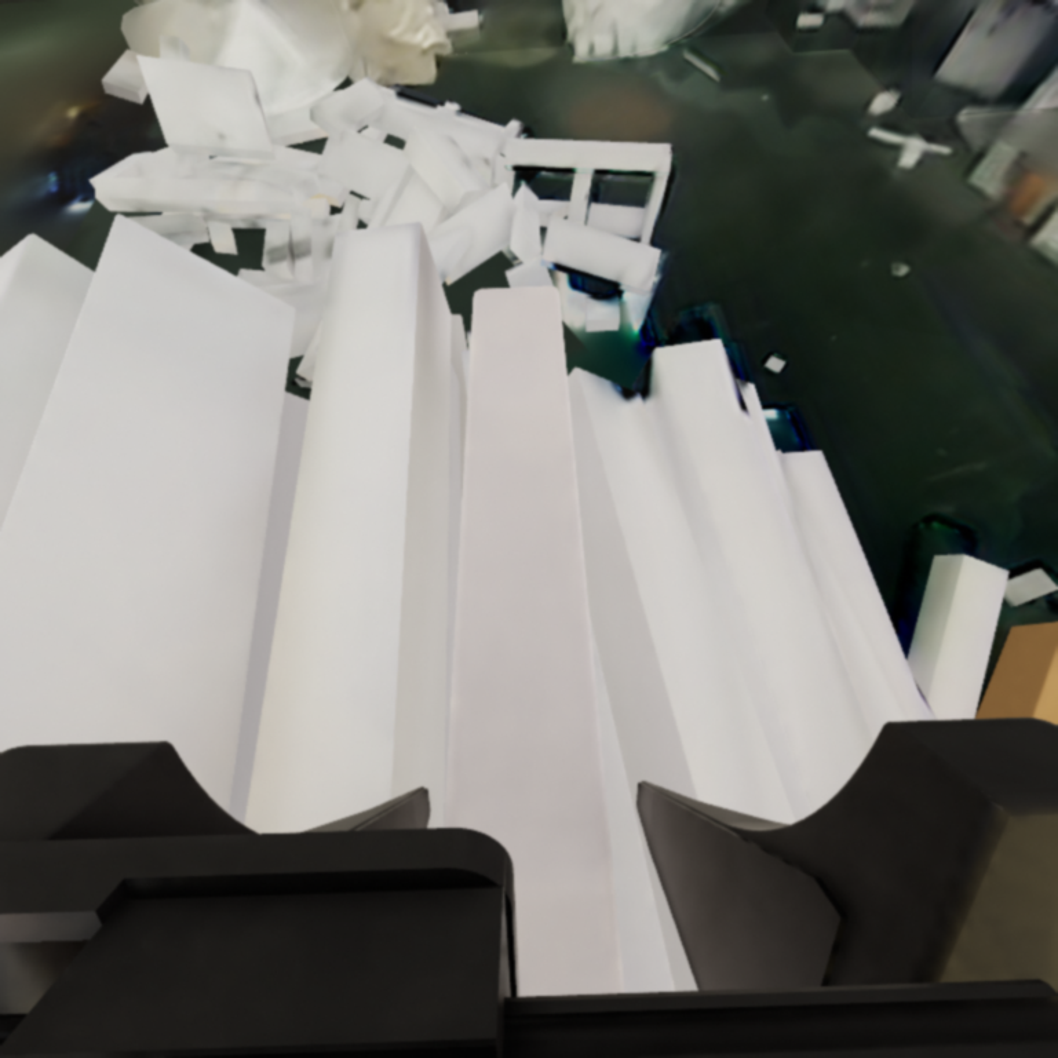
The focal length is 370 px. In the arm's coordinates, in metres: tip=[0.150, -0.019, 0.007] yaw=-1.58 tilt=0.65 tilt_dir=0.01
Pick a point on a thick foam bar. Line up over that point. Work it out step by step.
Thick foam bar: at (314, 740)
Spot straight below the gripper: (534, 773)
Gap right in the picture ≈ -0.088 m
Gap up in the picture ≈ 0.018 m
Picture right, in the arm's axes = (cos(yaw), sin(yaw)) = (cos(-1.58), sin(-1.58)) = (-0.009, -1.000)
Picture up, in the arm's axes = (-sin(yaw), cos(yaw)) = (1.000, -0.009)
Move = gap right · picture right + gap up · picture up = -0.088 · (-0.009, -1.000) + 0.018 · (1.000, -0.009) = (0.019, 0.088) m
Target = tip + move = (0.150, -0.019) + (0.019, 0.088) = (0.169, 0.069) m
Length of the move = √(0.019² + 0.088²) = 0.090 m
Lined up already (within 0.02 m)? 0.090 ≥ 0.02, so no
